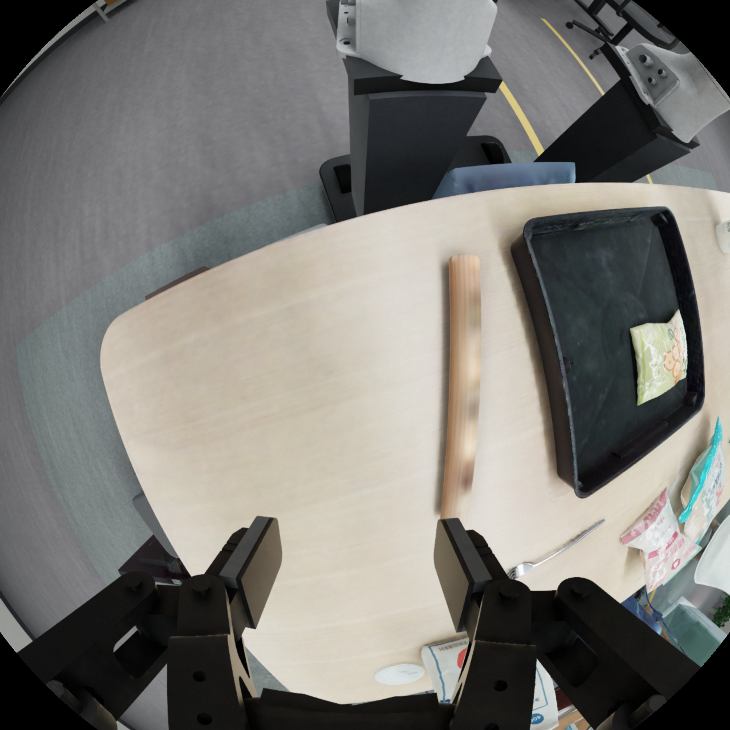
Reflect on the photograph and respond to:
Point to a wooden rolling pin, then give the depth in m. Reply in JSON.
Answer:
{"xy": [463, 411], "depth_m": 0.245}

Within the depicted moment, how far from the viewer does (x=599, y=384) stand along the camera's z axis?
0.271 m

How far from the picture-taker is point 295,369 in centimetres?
26.6

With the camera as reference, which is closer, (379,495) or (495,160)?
(379,495)

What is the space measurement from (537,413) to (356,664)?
42.4cm

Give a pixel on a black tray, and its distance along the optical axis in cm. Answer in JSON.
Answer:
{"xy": [596, 279], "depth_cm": 26.2}

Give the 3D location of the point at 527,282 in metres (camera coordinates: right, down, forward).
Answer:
(0.148, -0.075, 0.251)

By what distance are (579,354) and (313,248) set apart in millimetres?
280

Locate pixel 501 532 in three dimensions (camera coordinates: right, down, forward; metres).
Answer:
(0.150, 0.184, 0.285)

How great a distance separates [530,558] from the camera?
291 millimetres

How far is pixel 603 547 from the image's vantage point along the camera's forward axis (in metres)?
0.296

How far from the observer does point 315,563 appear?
0.283m

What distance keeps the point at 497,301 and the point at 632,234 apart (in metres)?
0.228

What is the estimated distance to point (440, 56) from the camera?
19.1 centimetres

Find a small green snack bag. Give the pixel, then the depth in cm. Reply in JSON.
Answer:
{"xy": [655, 343], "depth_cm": 24.7}

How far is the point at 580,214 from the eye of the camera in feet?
0.736

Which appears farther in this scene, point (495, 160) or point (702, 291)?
point (495, 160)

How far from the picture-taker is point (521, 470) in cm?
28.0

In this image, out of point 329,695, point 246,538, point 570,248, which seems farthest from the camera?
point 329,695

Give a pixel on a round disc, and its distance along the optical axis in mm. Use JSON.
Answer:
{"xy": [401, 673], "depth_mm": 302}

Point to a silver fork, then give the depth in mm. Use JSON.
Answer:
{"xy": [526, 570], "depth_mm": 288}

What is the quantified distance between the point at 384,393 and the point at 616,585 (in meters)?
0.538
